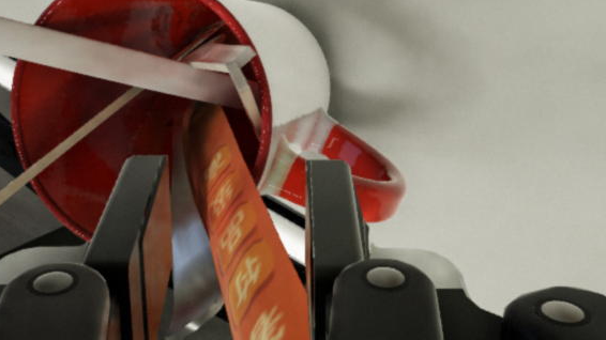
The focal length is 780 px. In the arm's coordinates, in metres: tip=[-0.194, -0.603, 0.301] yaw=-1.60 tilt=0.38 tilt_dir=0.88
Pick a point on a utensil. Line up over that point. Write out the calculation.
Utensil: pixel (243, 88)
Where the gripper would land: (409, 99)
Offset right in the picture ≈ -0.021 m
Offset up in the picture ≈ 0.016 m
Picture right, in the arm's axes = (cos(yaw), sin(yaw)) = (cos(-1.60), sin(-1.60)) = (-0.029, -1.000)
Picture up, in the arm's axes = (-sin(yaw), cos(yaw)) = (1.000, -0.029)
Move = offset right × picture right + offset up × picture up = -0.021 × (-0.029, -1.000) + 0.016 × (1.000, -0.029) = (0.017, 0.021) m
New position = tip + move = (-0.194, -0.603) + (0.017, 0.021) = (-0.177, -0.582) m
Distance to move = √(0.017² + 0.021²) = 0.027 m
Lined up before the move (within 0.02 m)? 0.027 ≥ 0.02, so no
